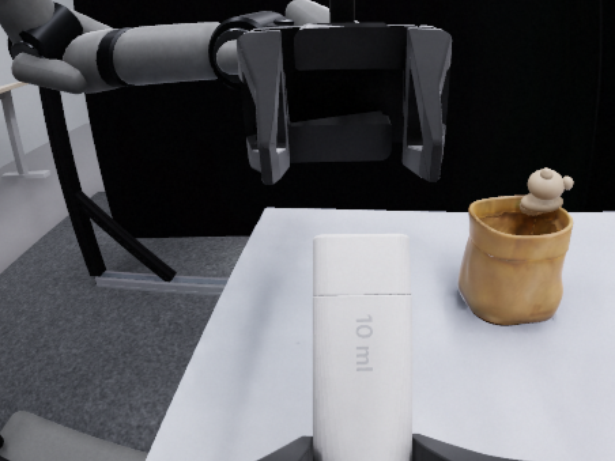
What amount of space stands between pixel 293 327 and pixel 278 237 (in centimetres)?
13.1

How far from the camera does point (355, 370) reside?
0.240ft

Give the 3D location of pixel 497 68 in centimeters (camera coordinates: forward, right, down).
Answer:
(121.9, 65.5, -55.6)

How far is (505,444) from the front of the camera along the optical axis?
0.600 ft

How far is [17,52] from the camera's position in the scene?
14.01 inches

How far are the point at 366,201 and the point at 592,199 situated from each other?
38.85 inches

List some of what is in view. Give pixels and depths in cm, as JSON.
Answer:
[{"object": "brown container", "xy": [491, 265], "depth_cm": 25.3}, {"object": "white tube", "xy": [374, 373], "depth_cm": 7.3}]

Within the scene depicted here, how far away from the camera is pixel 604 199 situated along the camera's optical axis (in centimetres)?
141.3

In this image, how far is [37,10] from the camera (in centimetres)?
32.9

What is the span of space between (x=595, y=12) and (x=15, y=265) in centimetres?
256.6

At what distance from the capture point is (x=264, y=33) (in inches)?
6.43

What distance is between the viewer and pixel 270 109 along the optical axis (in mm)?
132

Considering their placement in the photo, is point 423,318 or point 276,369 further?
point 423,318

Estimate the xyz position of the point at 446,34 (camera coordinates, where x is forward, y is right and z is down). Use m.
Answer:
(0.155, 0.060, -0.085)

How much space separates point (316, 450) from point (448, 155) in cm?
144.0

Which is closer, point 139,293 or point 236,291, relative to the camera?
point 236,291

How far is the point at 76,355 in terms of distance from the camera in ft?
3.530

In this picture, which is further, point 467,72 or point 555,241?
point 467,72
